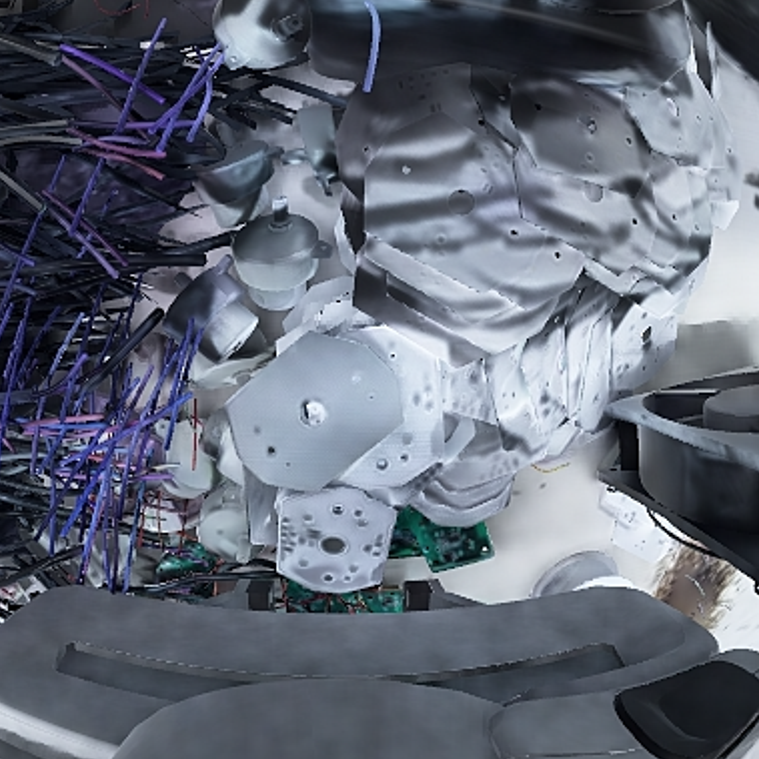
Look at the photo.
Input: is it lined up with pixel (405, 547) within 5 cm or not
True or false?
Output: true
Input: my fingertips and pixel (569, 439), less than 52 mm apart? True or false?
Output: false
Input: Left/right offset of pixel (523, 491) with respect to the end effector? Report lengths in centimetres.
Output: right: 8.8 cm
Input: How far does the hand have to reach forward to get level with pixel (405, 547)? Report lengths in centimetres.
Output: around 2.0 cm
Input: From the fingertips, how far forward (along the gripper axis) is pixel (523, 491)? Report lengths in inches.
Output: around 0.8 in
